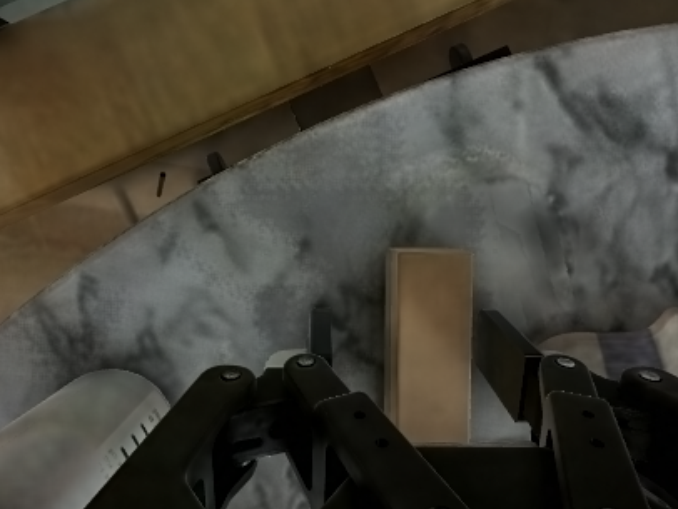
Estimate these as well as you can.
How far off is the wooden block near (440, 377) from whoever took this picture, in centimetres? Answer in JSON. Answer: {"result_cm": 14.8}
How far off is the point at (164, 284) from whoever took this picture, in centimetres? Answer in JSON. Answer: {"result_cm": 17.1}
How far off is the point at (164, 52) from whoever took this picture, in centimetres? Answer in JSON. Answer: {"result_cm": 18.8}
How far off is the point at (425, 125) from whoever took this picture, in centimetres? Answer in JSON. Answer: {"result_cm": 16.9}
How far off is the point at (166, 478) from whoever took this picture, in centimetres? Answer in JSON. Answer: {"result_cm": 7.8}
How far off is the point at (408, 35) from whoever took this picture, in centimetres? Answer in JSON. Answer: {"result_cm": 19.9}
